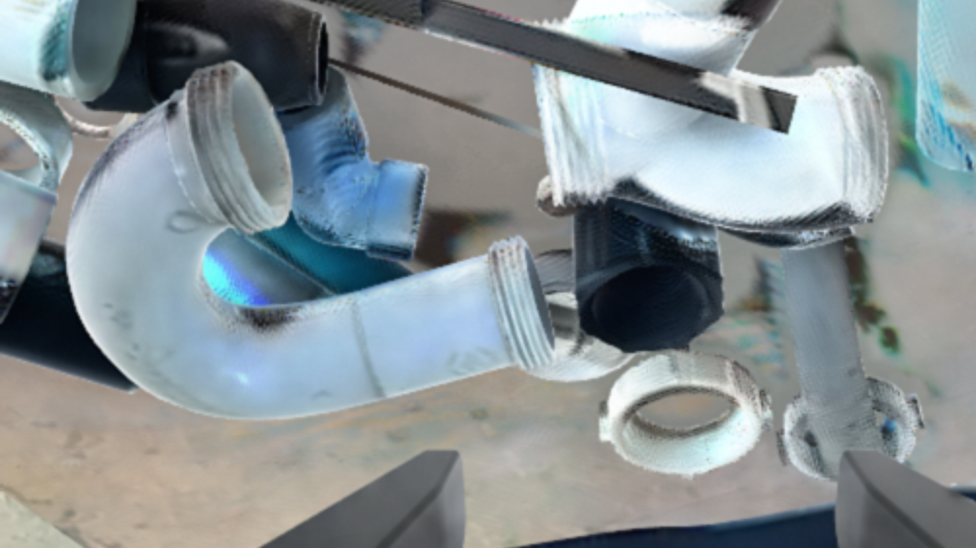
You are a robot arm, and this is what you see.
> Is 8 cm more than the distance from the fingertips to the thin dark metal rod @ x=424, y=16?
Nope.
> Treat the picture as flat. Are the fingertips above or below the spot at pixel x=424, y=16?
Below.
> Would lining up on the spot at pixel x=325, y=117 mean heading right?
Nope.
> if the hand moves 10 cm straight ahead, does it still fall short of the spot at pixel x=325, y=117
Yep.
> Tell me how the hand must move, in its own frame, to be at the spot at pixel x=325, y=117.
Left by 8.0 cm, down by 2.4 cm and forward by 18.9 cm.
